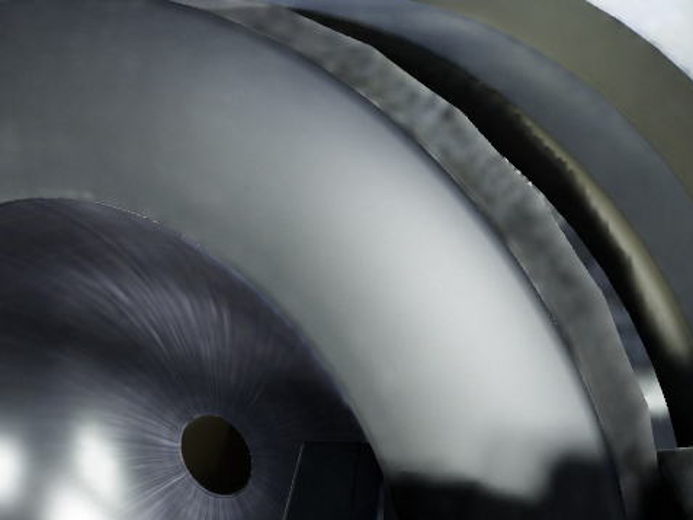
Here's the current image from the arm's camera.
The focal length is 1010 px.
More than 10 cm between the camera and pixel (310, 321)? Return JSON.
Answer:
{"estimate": false}
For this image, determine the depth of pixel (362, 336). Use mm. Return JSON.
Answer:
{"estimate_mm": 71}
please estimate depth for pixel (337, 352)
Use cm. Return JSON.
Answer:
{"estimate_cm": 7.3}
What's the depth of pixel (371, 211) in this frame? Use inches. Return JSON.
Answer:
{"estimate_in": 2.7}
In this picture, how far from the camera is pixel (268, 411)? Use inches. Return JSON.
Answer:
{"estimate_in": 3.8}
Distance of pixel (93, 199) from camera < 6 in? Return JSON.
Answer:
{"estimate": true}
